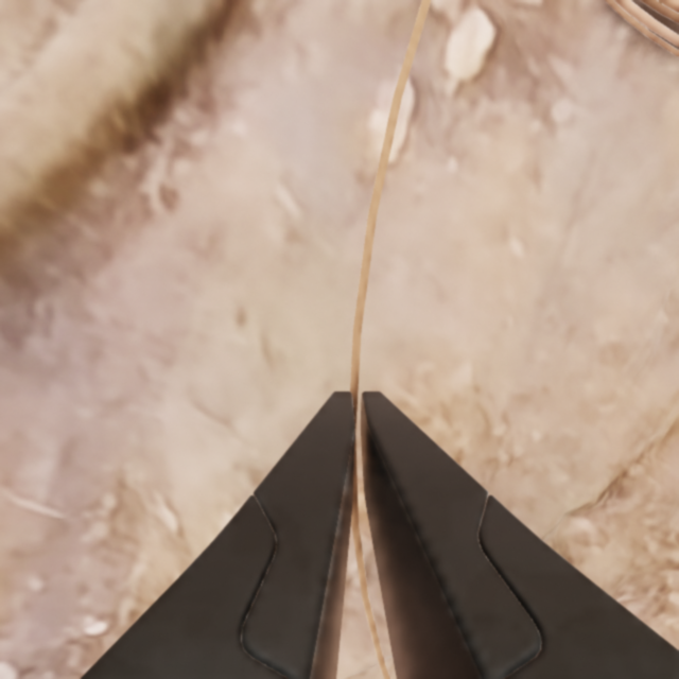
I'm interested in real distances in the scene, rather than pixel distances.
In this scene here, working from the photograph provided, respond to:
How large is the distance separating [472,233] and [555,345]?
0.097m

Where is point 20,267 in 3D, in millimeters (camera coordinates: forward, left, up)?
(211, 211, 47)

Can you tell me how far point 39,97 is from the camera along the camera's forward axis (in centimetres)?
17.2

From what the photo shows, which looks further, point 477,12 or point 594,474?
point 594,474

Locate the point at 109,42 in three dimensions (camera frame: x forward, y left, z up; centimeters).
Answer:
(17.2, 12.3, 15.9)

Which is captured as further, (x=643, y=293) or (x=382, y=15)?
(x=643, y=293)

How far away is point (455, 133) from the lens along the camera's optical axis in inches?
7.71

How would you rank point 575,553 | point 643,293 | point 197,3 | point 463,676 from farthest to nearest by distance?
point 575,553 → point 643,293 → point 197,3 → point 463,676

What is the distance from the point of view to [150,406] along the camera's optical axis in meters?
0.245

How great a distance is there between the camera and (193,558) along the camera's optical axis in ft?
0.774

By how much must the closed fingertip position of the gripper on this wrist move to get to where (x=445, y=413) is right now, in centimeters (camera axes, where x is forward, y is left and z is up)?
(13.5, -6.5, -3.1)

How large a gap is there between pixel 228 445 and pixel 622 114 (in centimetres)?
33.3

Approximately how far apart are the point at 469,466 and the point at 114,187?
30.8 cm

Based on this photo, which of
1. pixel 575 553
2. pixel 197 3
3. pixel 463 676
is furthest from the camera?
pixel 575 553

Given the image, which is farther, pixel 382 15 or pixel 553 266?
pixel 553 266

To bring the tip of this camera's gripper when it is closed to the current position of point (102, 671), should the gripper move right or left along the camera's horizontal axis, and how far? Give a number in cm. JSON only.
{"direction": "left", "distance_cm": 1.9}

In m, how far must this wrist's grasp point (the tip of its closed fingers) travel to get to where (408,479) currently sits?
0.033

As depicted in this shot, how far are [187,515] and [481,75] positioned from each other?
0.351 meters

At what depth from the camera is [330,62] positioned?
7.07 inches

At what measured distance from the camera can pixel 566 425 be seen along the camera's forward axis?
0.745 ft

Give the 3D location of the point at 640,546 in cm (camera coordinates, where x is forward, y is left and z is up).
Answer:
(23.6, -22.2, -15.3)

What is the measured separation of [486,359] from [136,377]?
25.2 cm

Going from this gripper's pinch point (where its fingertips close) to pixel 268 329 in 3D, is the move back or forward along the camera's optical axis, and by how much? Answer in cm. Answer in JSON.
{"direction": "forward", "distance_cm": 14.2}

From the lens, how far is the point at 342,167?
187mm

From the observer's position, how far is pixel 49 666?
249 millimetres

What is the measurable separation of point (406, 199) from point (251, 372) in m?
0.154

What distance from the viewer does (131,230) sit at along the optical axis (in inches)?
8.60
